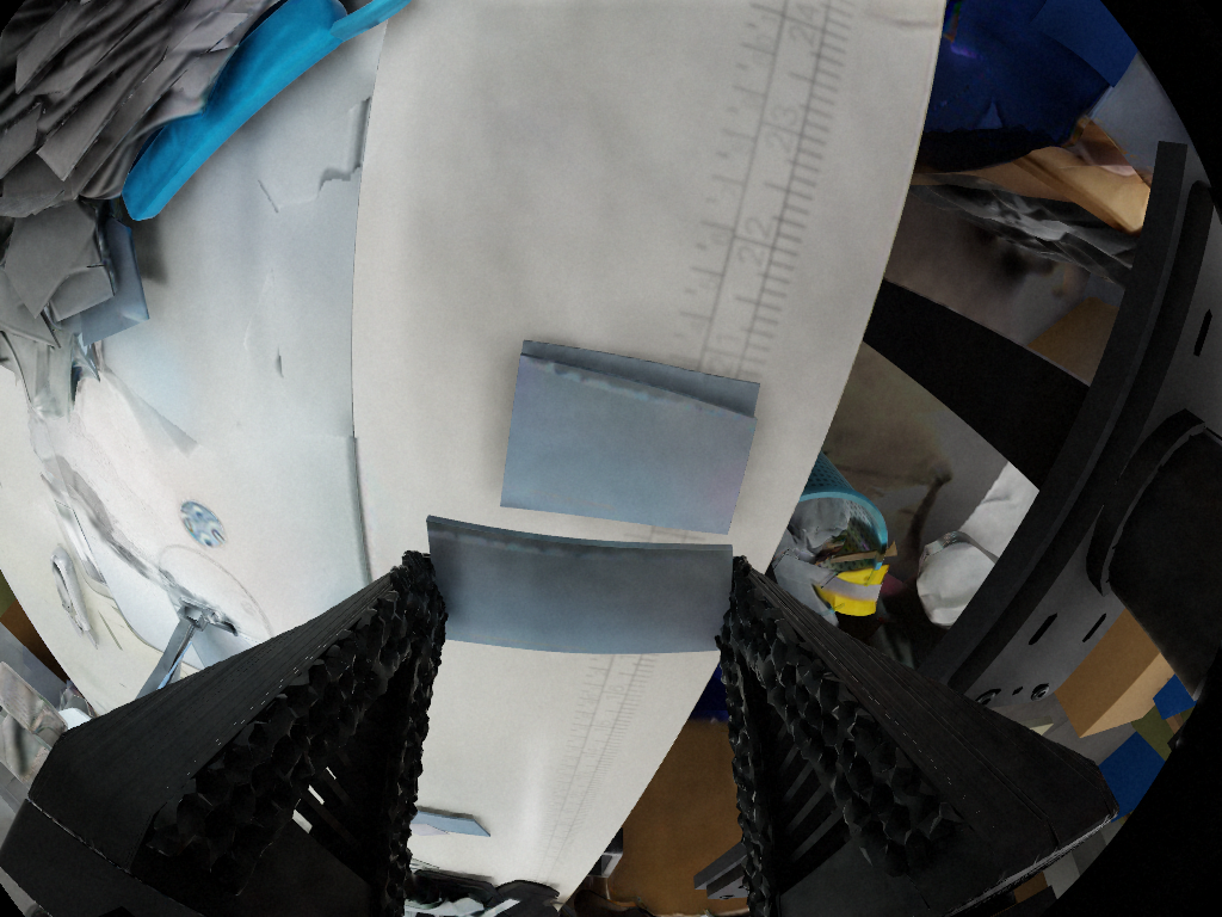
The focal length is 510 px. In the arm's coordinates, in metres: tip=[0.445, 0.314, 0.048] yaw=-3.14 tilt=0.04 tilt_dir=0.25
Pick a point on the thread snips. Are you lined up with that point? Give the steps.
Thread snips: pixel (69, 583)
Going straight down, the gripper lands at: (590, 497)
Gap right in the image ≈ -0.296 m
Gap up in the image ≈ -0.084 m
Image right, in the arm's axes = (cos(yaw), sin(yaw)) = (cos(-3.14), sin(-3.14)) = (-1.000, -0.002)
Image up, in the arm's axes = (-sin(yaw), cos(yaw)) = (0.002, -1.000)
Move = gap right * image right + gap up * image up = -0.296 * (-1.000, -0.002) + (-0.084) * (0.002, -1.000) = (0.296, 0.085) m
New position = tip + move = (0.445, 0.314) + (0.296, 0.085) = (0.741, 0.399) m
Distance to move = sqrt(0.296^2 + 0.085^2) = 0.308 m
Lined up (within 0.02 m)? 0.308 >= 0.02, so no
